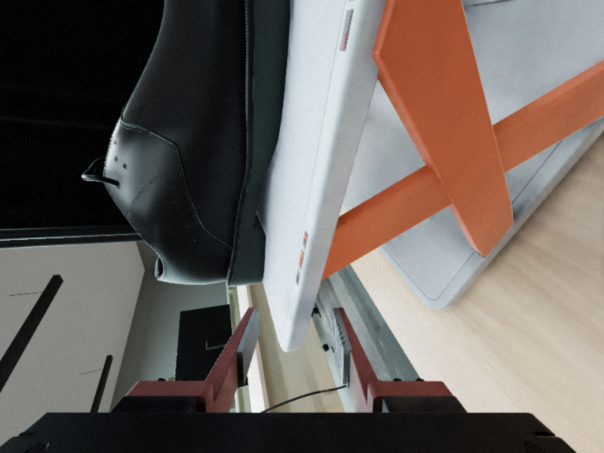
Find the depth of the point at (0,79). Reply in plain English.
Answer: Looking through the camera, the point at (0,79) is about 41.3in away.
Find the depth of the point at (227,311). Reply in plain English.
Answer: Looking through the camera, the point at (227,311) is about 66.2in away.
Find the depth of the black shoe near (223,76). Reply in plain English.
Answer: Looking through the camera, the black shoe near (223,76) is about 4.7in away.
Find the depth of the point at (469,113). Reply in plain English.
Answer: Looking through the camera, the point at (469,113) is about 3.8in away.
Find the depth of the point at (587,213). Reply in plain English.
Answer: Looking through the camera, the point at (587,213) is about 5.6in away.
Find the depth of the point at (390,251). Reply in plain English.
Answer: Looking through the camera, the point at (390,251) is about 11.2in away.
